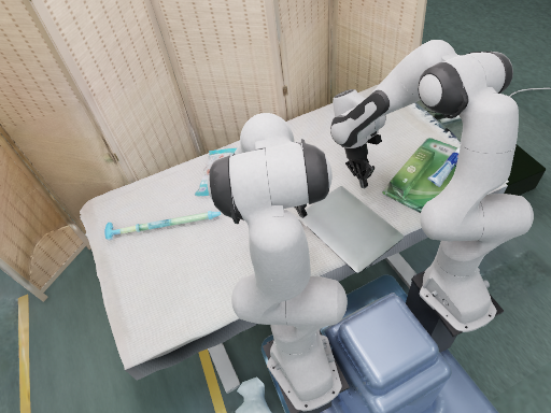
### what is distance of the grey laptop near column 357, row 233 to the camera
143 cm.

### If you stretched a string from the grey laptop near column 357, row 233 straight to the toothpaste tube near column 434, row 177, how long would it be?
37 cm.

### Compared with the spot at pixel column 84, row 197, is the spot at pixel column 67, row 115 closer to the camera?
Yes.

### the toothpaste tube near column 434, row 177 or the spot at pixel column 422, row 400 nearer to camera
The spot at pixel column 422, row 400.

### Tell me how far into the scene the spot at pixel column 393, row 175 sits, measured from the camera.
160 cm.

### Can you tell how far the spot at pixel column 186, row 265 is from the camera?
144 cm.

